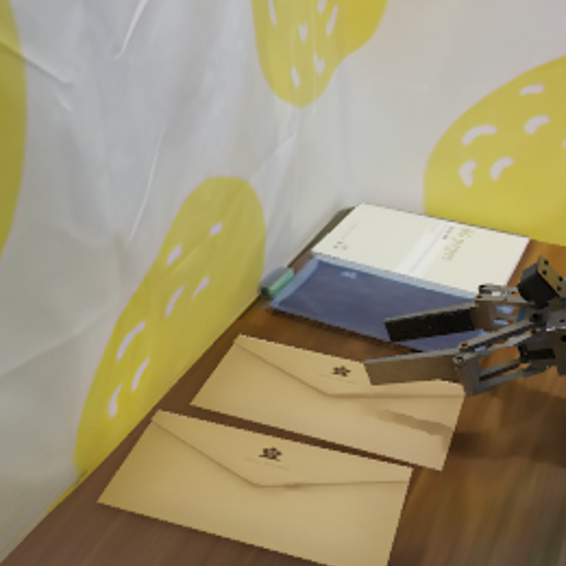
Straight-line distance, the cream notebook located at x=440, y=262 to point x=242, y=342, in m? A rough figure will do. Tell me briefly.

The distance is about 0.25m.

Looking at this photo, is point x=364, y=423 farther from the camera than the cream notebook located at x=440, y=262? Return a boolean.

False

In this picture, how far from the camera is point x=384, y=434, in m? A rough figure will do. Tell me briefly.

Roughly 0.65m from the viewpoint.

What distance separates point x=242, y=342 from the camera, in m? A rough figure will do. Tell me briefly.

Its depth is about 0.75m.

